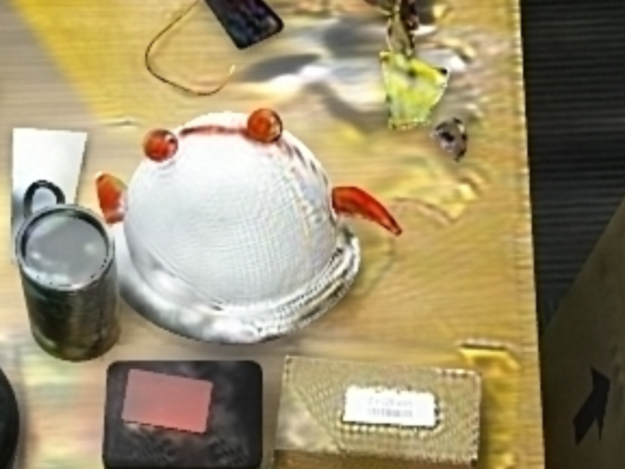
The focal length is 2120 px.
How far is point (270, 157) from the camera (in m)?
1.635
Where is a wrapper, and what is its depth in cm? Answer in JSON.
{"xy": [413, 92], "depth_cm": 190.1}
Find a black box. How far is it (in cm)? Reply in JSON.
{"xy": [172, 422], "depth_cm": 167.2}
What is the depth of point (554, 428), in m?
2.287
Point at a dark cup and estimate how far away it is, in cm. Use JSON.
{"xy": [85, 276], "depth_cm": 168.0}
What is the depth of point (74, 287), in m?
1.664
